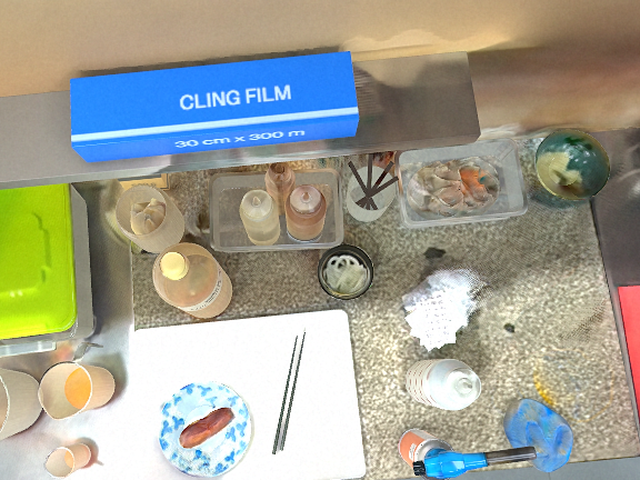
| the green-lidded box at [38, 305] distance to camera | 101.8 centimeters |
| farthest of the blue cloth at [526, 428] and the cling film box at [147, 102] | the blue cloth |
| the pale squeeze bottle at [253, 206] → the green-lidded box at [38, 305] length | 41.6 centimeters |
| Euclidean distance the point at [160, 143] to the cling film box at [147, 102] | 5.4 centimeters |
